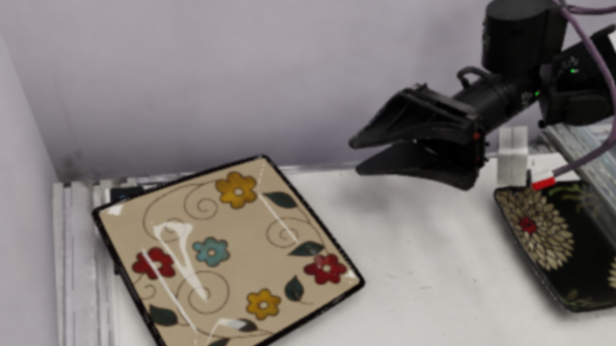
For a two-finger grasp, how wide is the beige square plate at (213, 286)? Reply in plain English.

I'd estimate 21.7 centimeters.

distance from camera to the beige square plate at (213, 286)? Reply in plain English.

42.1 centimeters, roughly.

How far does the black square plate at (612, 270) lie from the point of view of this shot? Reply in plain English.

Roughly 56.9 centimeters.

